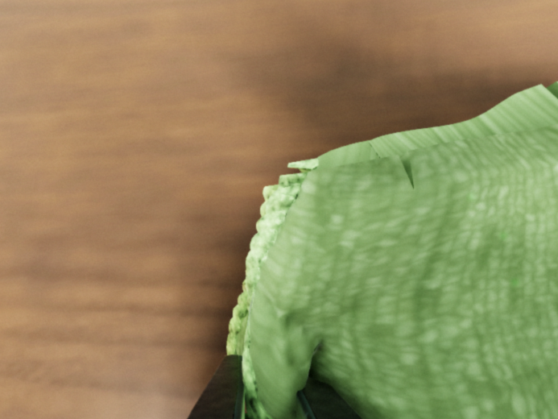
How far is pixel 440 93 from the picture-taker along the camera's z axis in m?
0.14

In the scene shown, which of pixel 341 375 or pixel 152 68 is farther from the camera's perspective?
pixel 152 68

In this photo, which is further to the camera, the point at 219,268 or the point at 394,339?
the point at 219,268

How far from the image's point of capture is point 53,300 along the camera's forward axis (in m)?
0.11

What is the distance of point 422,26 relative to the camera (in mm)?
150

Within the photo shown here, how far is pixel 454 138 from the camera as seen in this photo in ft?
0.25

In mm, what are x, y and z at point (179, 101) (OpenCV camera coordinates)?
(-43, -46, 135)

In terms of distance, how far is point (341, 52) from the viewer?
0.475 ft

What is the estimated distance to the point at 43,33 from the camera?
0.468ft

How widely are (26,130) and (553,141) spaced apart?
168 millimetres

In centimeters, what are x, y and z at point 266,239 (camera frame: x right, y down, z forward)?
(-0.3, 0.6, 6.6)

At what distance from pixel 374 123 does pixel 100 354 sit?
13.1 centimetres

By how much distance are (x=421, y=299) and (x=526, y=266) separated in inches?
0.67

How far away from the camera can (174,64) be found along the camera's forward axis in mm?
140

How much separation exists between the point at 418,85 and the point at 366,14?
0.04 m

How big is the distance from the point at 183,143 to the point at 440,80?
10.8 centimetres

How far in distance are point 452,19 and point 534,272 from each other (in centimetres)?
13.7

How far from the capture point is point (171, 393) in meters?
0.10

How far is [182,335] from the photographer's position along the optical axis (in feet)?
0.36

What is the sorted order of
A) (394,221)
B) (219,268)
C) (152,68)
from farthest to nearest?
(152,68) → (219,268) → (394,221)

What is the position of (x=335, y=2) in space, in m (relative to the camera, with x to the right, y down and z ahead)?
(0.025, -0.095, 0.153)

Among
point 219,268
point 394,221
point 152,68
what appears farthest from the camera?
point 152,68
